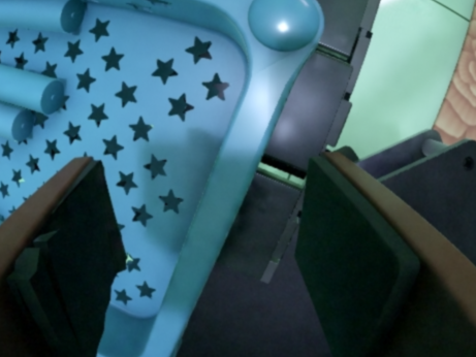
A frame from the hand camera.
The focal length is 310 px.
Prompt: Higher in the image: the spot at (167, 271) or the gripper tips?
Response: In the image, the gripper tips appear higher than the spot at (167, 271).

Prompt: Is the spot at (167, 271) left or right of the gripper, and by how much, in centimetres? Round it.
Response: Roughly 2 cm to the left.

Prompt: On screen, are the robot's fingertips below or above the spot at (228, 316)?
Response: The robot's fingertips appear above the spot at (228, 316) in the photo.

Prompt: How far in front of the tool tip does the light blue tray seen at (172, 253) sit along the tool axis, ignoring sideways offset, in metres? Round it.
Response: It's 0.07 m.

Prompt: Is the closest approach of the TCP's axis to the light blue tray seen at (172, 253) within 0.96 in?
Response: no

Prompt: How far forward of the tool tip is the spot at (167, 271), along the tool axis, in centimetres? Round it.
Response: Around 6 cm to go.

